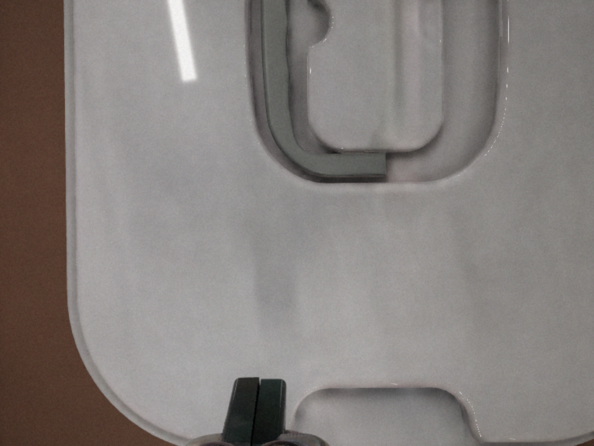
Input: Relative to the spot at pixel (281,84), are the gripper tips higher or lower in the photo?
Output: lower
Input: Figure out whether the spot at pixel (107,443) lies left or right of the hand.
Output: left
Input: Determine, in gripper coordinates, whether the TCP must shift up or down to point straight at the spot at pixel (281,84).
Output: up
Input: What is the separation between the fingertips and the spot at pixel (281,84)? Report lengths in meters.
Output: ~0.117 m
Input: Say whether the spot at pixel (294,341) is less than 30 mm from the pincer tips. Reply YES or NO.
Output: NO
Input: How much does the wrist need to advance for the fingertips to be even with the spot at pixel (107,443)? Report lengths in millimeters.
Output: ~188 mm
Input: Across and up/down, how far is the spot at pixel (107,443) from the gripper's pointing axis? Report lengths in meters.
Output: left: 0.114 m, down: 0.121 m
